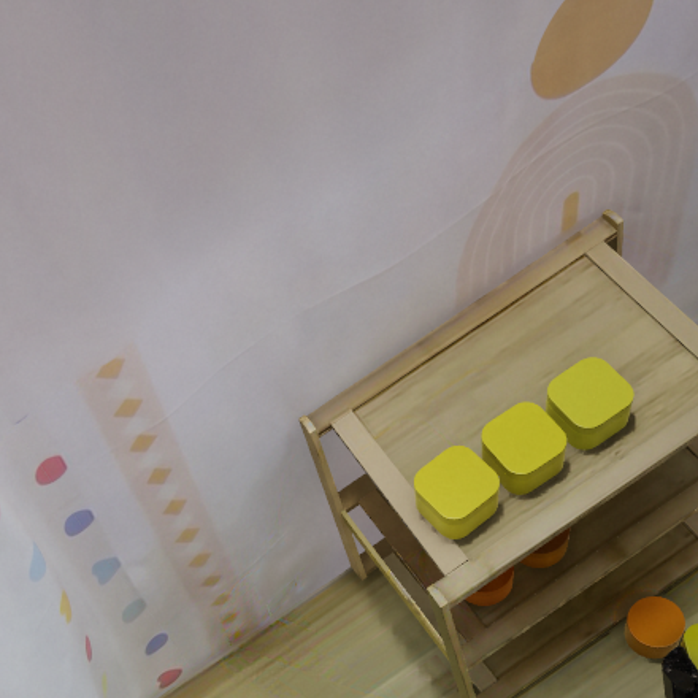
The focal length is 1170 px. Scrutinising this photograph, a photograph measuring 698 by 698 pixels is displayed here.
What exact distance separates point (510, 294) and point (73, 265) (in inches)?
18.68

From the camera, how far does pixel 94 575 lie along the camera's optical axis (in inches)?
37.31

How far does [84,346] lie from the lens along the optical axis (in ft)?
2.483

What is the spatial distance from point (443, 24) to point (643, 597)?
2.068ft

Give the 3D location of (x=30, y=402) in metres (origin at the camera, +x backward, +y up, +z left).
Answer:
(-0.756, -0.034, 0.209)

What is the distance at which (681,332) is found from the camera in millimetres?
1029

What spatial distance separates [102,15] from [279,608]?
2.489ft

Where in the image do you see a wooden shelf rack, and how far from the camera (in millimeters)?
(654, 546), 1208 millimeters

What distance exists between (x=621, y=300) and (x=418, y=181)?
257 mm

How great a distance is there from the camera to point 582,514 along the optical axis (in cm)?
94.9

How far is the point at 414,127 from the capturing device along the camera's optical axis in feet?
2.793

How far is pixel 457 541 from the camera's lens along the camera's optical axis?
0.947 meters

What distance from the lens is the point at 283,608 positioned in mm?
1242

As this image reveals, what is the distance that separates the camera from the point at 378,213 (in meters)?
0.888

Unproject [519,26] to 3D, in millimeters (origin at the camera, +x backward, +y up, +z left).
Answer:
(-862, 216, -112)
